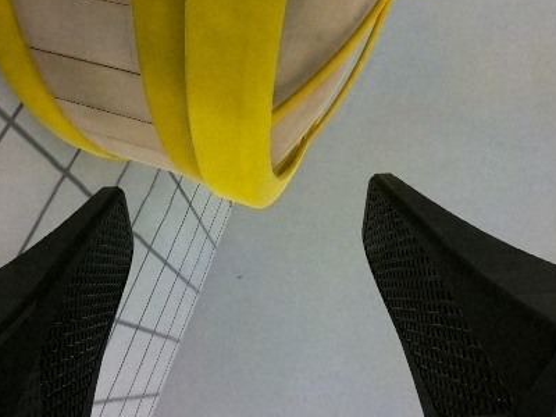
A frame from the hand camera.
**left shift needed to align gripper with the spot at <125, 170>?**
Yes

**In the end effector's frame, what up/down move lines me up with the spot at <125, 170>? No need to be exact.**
0.04 meters down

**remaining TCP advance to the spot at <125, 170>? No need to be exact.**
0.09 meters

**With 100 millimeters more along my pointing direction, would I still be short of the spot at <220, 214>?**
Yes

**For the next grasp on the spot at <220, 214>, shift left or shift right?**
Left

